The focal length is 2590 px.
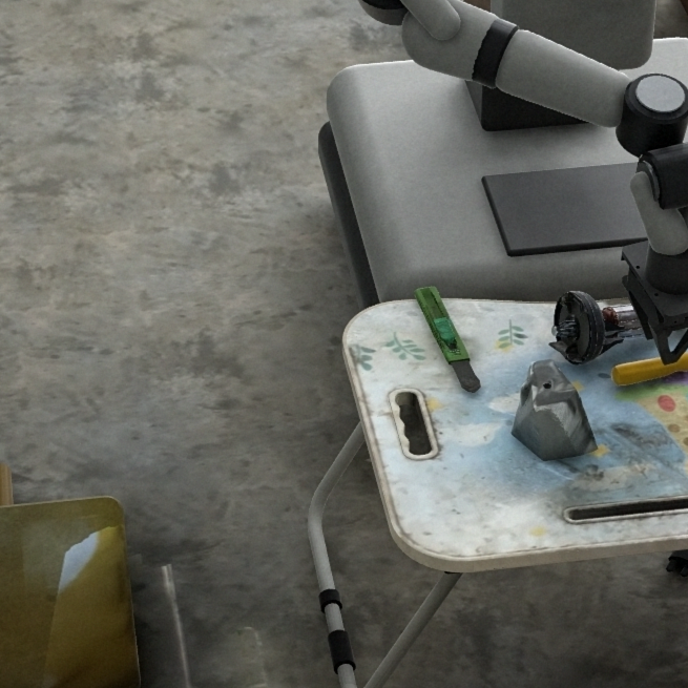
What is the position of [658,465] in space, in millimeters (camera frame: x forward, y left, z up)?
(2450, -297, -115)

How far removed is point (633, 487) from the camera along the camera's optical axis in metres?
2.425

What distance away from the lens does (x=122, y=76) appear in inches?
135.85

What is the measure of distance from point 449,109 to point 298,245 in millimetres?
267

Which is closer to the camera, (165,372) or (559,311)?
(559,311)

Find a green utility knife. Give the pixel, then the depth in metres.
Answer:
[451,335], 2.588 metres

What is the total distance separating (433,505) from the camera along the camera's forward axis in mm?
2405

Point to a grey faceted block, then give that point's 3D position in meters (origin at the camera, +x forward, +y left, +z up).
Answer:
(539, 414), at (2.427, -0.183, -0.066)

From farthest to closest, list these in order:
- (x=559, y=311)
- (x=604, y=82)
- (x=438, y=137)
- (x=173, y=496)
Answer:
(x=438, y=137)
(x=173, y=496)
(x=559, y=311)
(x=604, y=82)

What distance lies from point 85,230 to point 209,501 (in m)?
0.529

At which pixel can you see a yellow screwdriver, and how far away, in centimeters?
[629, 369], 253.2 centimeters

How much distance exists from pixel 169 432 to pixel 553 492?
59.5cm

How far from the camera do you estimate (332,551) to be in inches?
106.90

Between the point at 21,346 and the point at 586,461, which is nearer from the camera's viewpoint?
the point at 586,461

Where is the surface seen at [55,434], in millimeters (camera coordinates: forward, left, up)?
(2866, 320, -100)

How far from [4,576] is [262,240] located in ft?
2.291

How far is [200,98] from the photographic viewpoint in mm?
3408

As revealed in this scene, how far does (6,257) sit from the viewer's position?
3.127m

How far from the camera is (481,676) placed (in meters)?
2.572

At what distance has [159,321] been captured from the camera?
9.931ft
